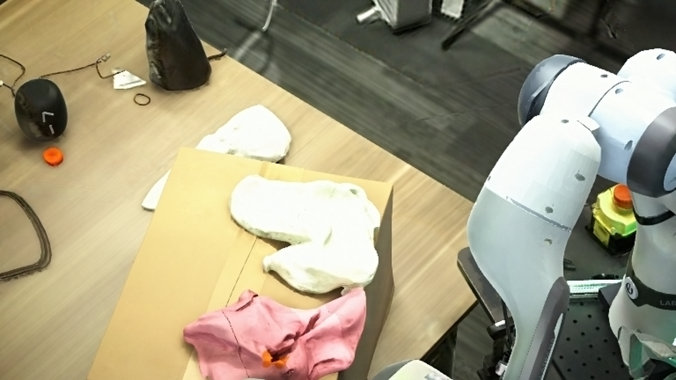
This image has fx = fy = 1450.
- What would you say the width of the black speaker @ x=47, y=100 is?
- 9 cm
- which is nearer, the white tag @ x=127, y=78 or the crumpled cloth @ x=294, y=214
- The nearer one is the crumpled cloth.
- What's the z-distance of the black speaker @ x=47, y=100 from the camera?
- I'd estimate 266 cm.
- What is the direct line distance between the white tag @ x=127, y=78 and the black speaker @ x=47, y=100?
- I'd say 22 cm.
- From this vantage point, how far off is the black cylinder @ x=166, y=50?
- Roughly 274 cm.
